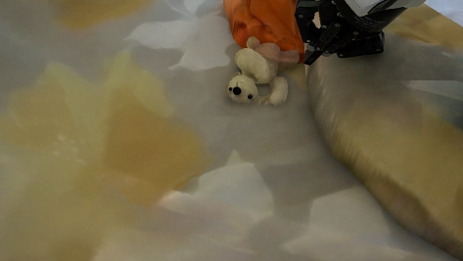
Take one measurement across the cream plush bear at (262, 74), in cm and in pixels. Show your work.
Actual size ≈ 8.7 cm
Endpoints: (238, 67), (287, 83)
Size in pixels = √((287 - 238)² + (83 - 67)²) = 52 px
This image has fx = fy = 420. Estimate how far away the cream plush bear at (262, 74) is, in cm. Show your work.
Depth = focal length · actual size / size in pixels = 420 · 8.7 / 52 = 70.3 cm
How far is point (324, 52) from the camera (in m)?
0.56
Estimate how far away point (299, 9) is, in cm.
50.8
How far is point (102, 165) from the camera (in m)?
0.57
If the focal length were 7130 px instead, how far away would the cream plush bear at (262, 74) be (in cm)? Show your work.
Depth = focal length · actual size / size in pixels = 7130 · 8.7 / 52 = 1192.9 cm
